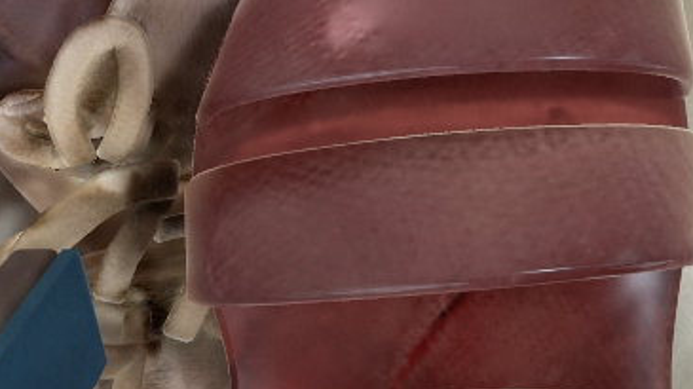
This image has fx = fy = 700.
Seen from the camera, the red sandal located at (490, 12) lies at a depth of 3.4 inches.
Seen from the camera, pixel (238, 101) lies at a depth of 3.8 inches.
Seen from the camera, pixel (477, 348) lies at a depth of 4.1 inches.
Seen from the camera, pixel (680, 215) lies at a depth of 3.1 inches.
